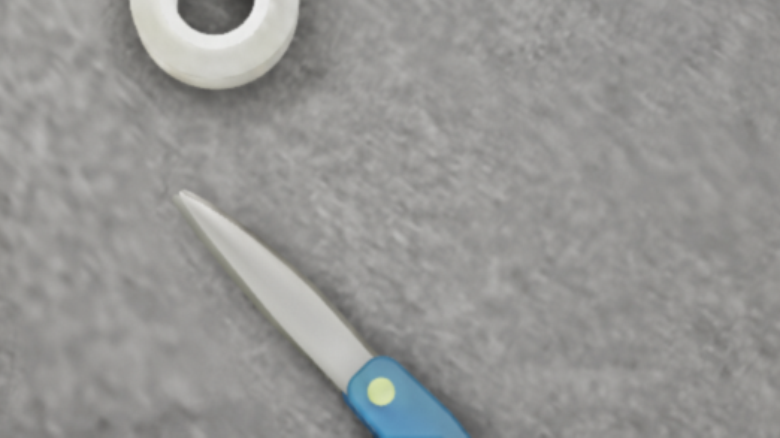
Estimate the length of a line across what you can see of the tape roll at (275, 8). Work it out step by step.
Physical size ≈ 5.3 cm
Opposite edges: (130, 0), (298, 0)
Apparent size = 298 − 130 = 168 px
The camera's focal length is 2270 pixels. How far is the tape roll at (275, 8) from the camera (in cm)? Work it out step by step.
Depth = focal length × physical size / apparent size = 2270 × 5.3 / 168 = 71.6 cm
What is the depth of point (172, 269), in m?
0.725
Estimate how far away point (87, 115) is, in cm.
73.0
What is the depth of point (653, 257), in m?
0.730
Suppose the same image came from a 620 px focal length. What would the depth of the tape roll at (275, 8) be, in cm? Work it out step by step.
Depth = focal length × physical size / apparent size = 620 × 5.3 / 168 = 19.6 cm
